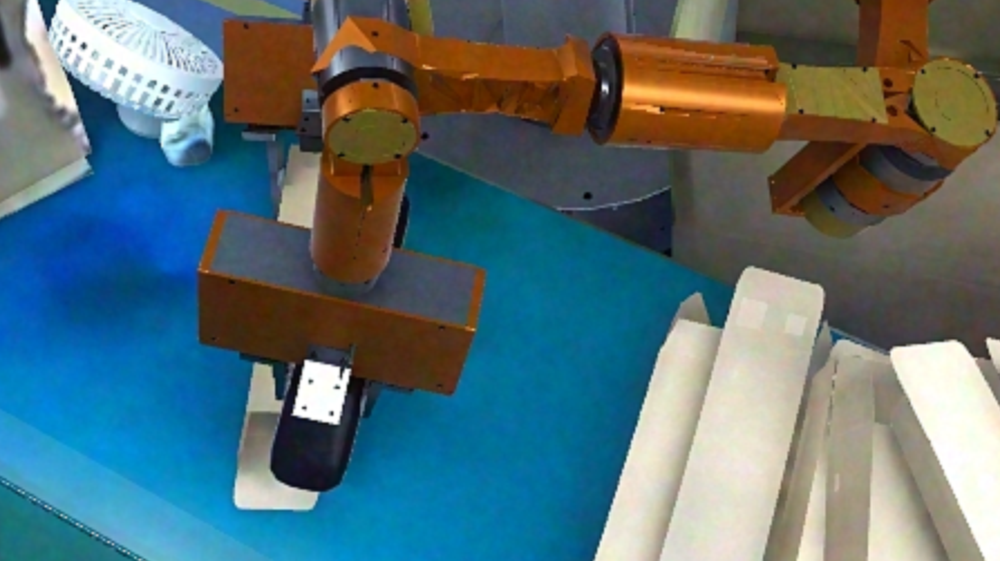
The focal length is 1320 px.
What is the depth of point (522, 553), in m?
0.984
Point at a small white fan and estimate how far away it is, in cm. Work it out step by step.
Pixel: (121, 65)
Edge pixels: (58, 1), (214, 124)
Size in pixels = √((214 - 58)² + (124 - 1)²) = 199 px
Physical size ≈ 16.7 cm
Depth = focal length · physical size / size in pixels = 1320 · 16.7 / 199 = 110.8 cm
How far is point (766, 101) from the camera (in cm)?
69.5
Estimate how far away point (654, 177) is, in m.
1.744
